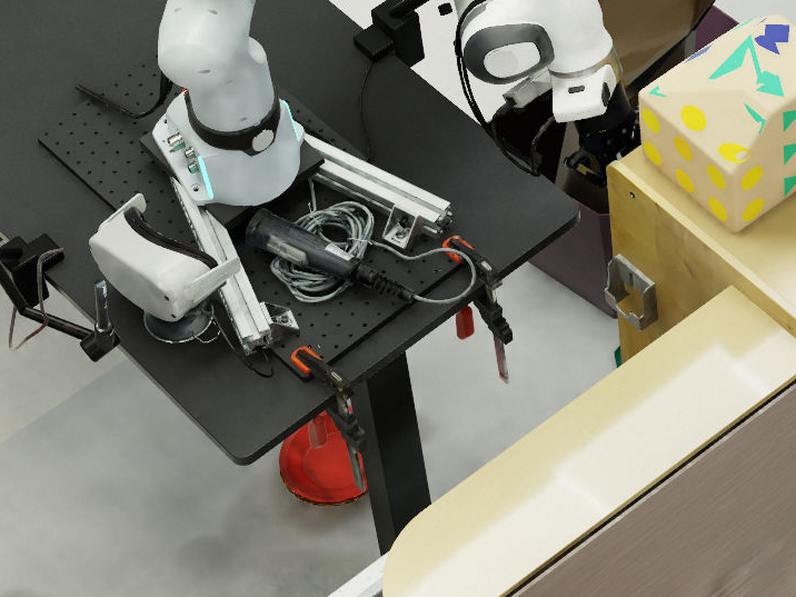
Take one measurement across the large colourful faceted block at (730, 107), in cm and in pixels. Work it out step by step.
Real span ~ 21.0 cm
Endpoints: (693, 53), (790, 194)
Apparent span = sqrt((790 - 693)**2 + (194 - 53)**2) = 171 px
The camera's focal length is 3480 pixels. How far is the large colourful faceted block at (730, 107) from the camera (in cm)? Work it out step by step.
Distance = focal length * real span / apparent span = 3480 * 21.0 / 171 = 427.4 cm
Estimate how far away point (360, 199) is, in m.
4.741
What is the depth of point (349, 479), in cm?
532.8
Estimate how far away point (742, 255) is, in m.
4.240
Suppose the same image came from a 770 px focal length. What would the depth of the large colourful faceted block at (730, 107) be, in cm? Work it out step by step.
Distance = focal length * real span / apparent span = 770 * 21.0 / 171 = 94.6 cm
